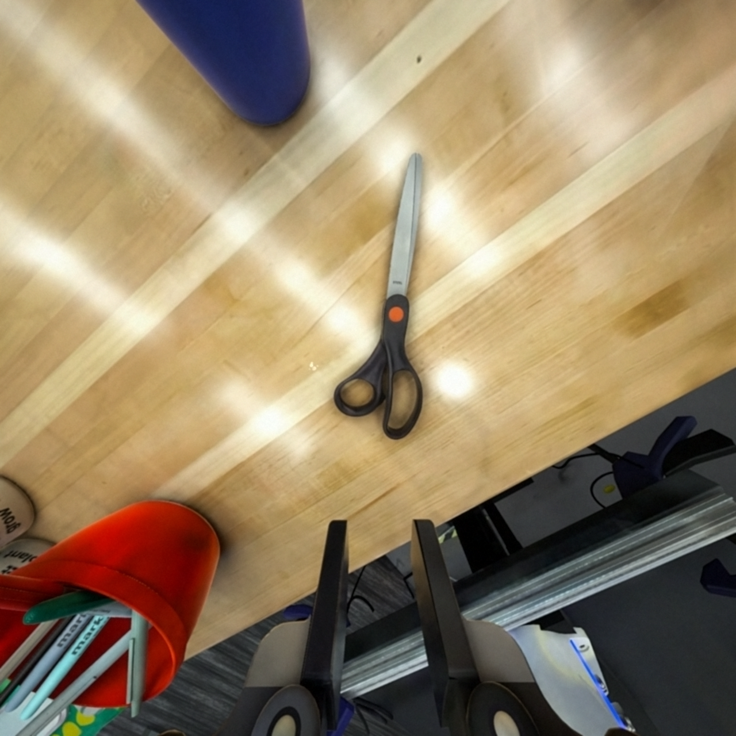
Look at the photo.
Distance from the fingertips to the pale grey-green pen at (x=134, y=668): 10.2 inches.
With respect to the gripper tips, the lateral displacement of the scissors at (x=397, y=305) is 0.6 inches right.
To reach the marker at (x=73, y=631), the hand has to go left.
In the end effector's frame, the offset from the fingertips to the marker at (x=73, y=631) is 9.3 inches left, 6.3 inches down and 2.1 inches forward.
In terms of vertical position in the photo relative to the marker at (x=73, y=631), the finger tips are further up.
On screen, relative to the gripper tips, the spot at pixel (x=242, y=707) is lower.
